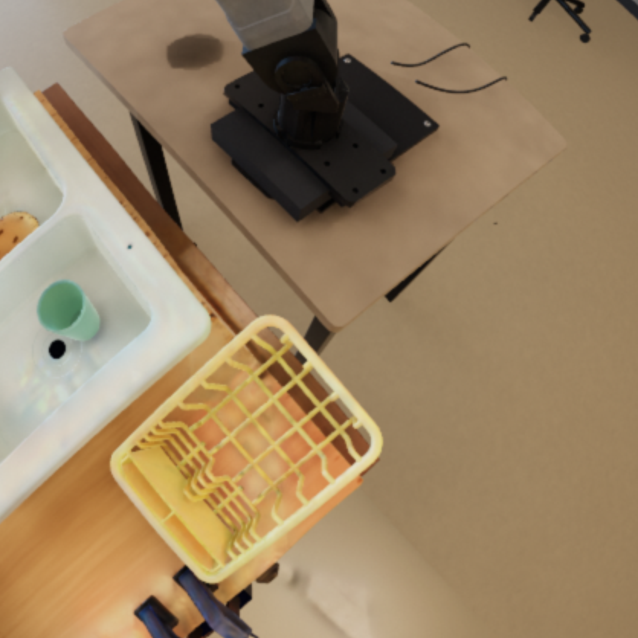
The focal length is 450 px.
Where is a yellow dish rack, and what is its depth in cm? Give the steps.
Pixel: (136, 470)
Edges: (186, 383), (302, 520)
Span in the image = √((302 − 186)² + (520 − 383)²) = 180 px
Physical span ≈ 13.0 cm
Distance from the camera = focal length × physical span / span in the image = 450 × 13.0 / 180 = 32.5 cm
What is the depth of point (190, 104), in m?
0.43
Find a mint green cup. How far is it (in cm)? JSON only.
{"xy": [64, 309], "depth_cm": 31.8}
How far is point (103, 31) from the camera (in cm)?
43.4
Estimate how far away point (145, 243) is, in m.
0.30
